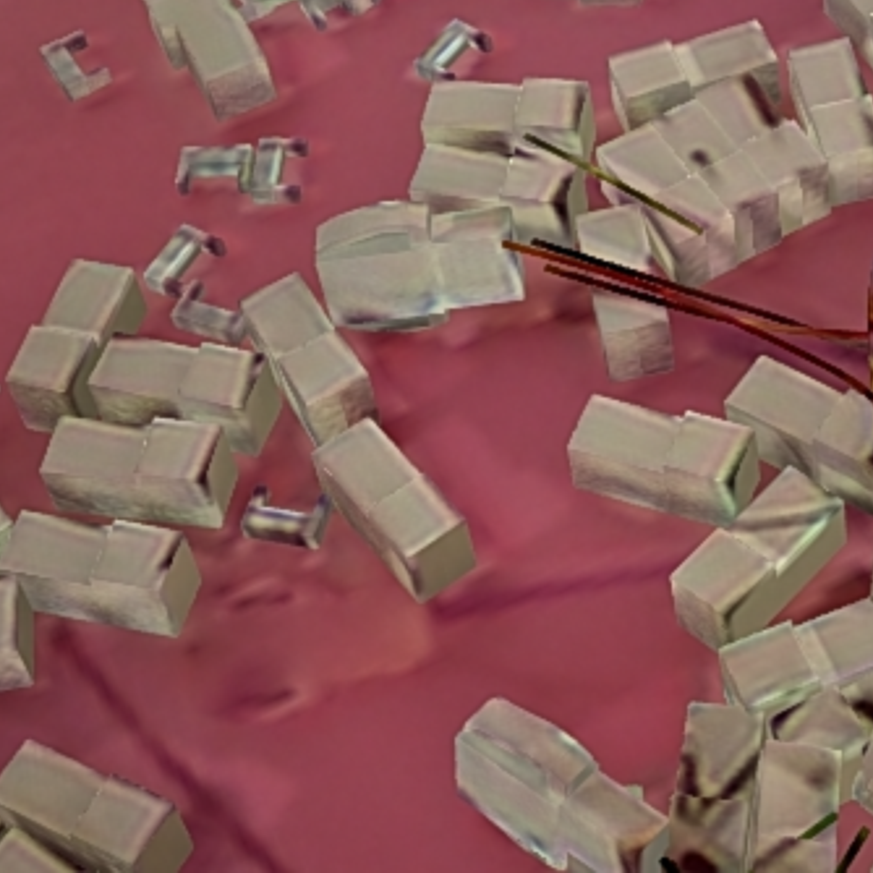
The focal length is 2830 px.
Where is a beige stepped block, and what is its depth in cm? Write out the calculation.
Pixel: (129, 573)
Edges: (2, 551), (198, 588)
Span in the image = sqrt((198 - 2)**2 + (588 - 551)**2) = 199 px
Actual span ~ 2.7 cm
Distance = focal length * actual span / span in the image = 2830 * 2.7 / 199 = 38.4 cm
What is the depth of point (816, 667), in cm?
36.3
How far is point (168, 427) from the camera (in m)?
0.392
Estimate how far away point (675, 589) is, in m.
0.372
